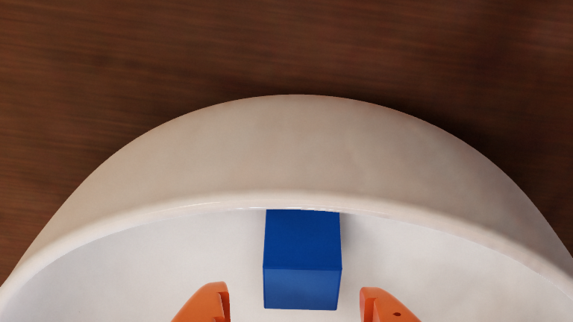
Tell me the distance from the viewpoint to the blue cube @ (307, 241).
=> 0.150 metres
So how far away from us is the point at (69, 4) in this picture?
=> 0.131 metres
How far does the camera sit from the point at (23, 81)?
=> 0.146 metres
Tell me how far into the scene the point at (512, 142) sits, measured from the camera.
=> 0.150 metres
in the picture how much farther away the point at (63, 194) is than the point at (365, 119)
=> 0.059 metres
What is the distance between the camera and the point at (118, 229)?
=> 0.096 metres
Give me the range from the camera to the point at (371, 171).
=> 0.096 metres
